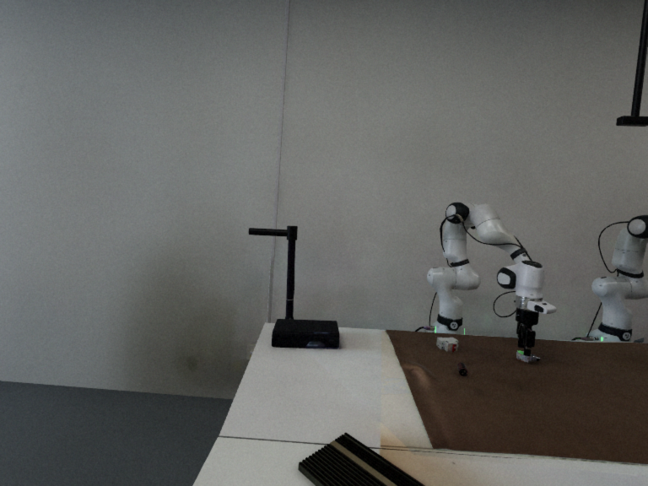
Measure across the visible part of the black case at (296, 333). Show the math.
Real size ≈ 26.5 cm
Edge pixels: (272, 332), (338, 335)
Size in the image = sqrt((338 - 272)^2 + (335 - 332)^2) = 66 px
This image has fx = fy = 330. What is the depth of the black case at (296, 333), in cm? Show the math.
Distance from the camera = focal length * real size / size in the image = 330 * 26.5 / 66 = 132.5 cm
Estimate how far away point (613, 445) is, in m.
0.80
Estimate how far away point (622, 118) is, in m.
1.13
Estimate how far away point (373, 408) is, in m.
0.91
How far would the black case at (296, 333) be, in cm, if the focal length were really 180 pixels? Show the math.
Distance from the camera = focal length * real size / size in the image = 180 * 26.5 / 66 = 72.3 cm
